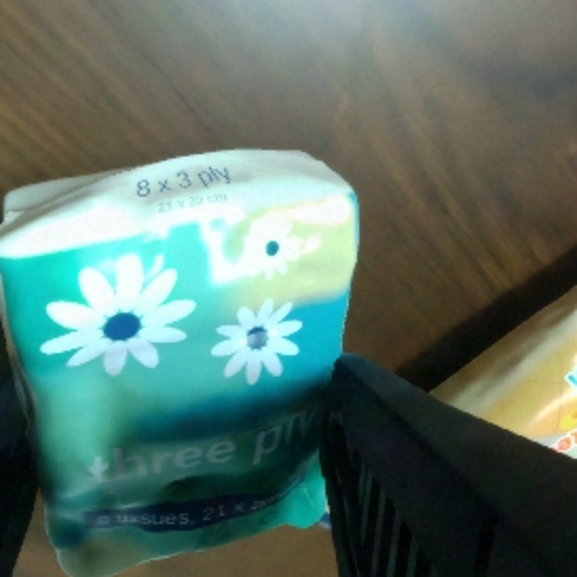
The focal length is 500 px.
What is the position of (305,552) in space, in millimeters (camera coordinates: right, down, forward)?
(3, 106, 242)

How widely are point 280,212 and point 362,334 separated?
11.0cm

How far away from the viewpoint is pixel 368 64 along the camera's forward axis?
0.116 metres

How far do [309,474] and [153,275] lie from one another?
0.194 ft

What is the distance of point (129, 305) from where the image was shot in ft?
0.199

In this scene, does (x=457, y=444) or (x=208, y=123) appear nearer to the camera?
(x=457, y=444)

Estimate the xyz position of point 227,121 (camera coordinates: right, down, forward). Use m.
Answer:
(-0.016, -0.041, 0.112)

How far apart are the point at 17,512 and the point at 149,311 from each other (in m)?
0.046

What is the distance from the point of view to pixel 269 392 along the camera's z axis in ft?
0.257

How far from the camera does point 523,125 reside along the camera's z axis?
143 mm

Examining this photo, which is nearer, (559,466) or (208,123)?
(559,466)

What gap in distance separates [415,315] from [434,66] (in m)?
0.083

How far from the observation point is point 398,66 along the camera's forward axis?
119 mm

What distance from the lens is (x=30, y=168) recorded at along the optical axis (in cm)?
10.2

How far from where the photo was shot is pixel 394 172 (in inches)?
5.43

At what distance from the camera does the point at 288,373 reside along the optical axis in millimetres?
79
